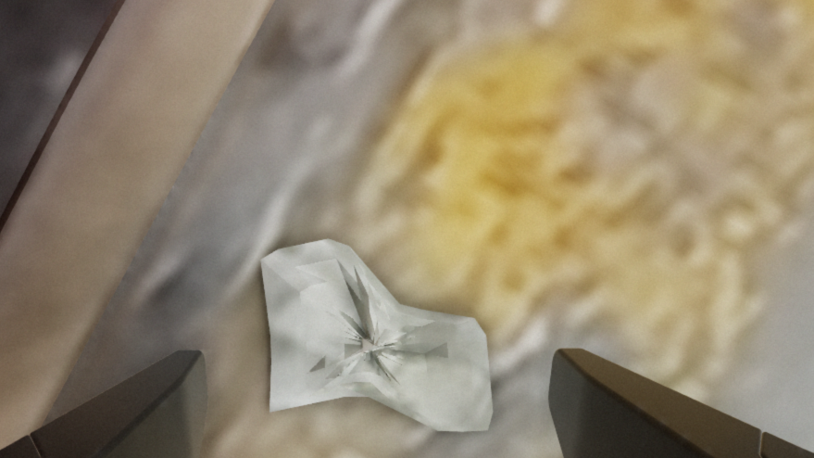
To center point (347, 30) on the tool axis, the gripper moves 0.005 m to the left and 0.052 m up.
To center point (548, 263) on the tool axis, the gripper moves 0.030 m to the right and 0.015 m up.
To center point (455, 222) on the tool axis, the gripper moves 0.014 m to the right and 0.021 m up.
Along the gripper's pointing direction, point (548, 263) lies ahead of the fingertips by 0.014 m.
The distance from the camera to point (347, 30) is 0.118 m.
